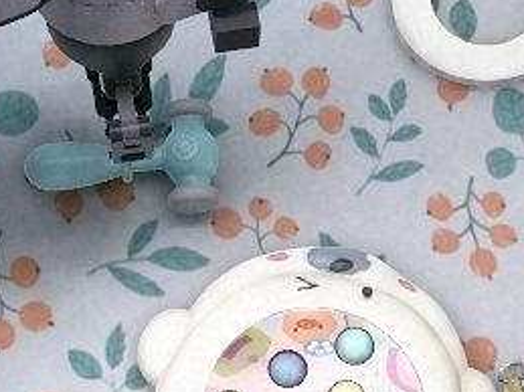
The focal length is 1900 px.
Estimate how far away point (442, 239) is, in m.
1.262
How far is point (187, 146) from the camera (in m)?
1.236
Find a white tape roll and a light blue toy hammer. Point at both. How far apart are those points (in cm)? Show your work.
White tape roll: pixel (413, 37), depth ≈ 129.5 cm
Light blue toy hammer: pixel (195, 164), depth ≈ 123.6 cm
Gap across the image ≈ 17.3 cm
Depth gap = 129.5 - 123.6 = 5.9 cm
Distance = sqrt(gap across the image^2 + depth gap^2) = sqrt(17.3^2 + 5.9^2) = 18.3 cm
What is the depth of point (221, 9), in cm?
103.8
